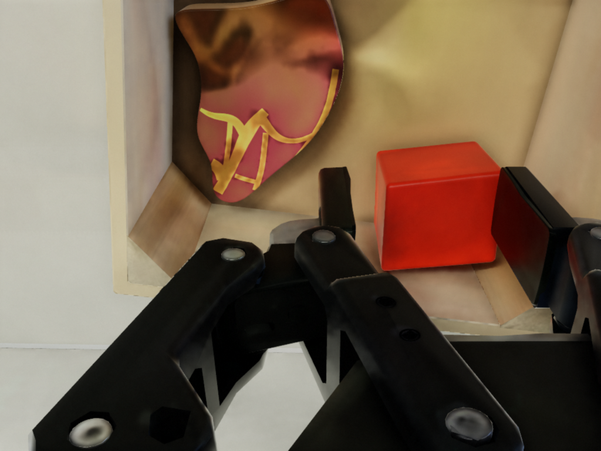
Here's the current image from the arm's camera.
(1) The toy food @ (x=285, y=56) — depth (meters)? Roughly is fine. Number only.
Solution: 0.19
(2) what is distance of the red block @ (x=456, y=215) to the camera
Give it in meters. Roughly is fine. Number only.
Solution: 0.18
(3) what depth is the surface at (x=39, y=62) at
Give it in meters. Roughly is fine. Number only.
Solution: 0.21
(4) closest to cam between the surface at (x=95, y=447) and the surface at (x=33, y=331)?
Solution: surface at (x=95, y=447)
(5) Find the distance between the surface at (x=587, y=263) and the camera. Give it in meters. Roughly is fine. Number only.
Solution: 0.11
(6) how far apart the red block @ (x=456, y=215) and the toy food @ (x=285, y=56)
Give it in meters. Roughly is fine. Number only.
Solution: 0.07
(7) Judge whether the surface at (x=403, y=238) lies more than 0.07 m away from the camera.
Solution: Yes.
(8) Would you say the surface at (x=158, y=195) sits under 0.35 m away from the camera?
Solution: Yes.
